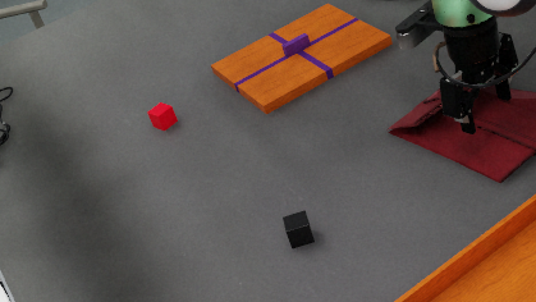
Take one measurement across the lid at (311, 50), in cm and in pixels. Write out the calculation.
Real span ≈ 30.5 cm
Edge pixels: (236, 90), (364, 23)
Span in pixels = √((364 - 236)² + (90 - 23)²) = 144 px
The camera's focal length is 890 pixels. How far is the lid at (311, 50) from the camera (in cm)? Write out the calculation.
Distance = focal length · real span / span in pixels = 890 · 30.5 / 144 = 188.5 cm
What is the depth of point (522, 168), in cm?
137.3
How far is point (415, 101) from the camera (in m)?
1.60
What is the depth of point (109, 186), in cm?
163.9
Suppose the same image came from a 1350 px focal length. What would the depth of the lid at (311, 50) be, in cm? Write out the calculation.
Distance = focal length · real span / span in pixels = 1350 · 30.5 / 144 = 285.9 cm
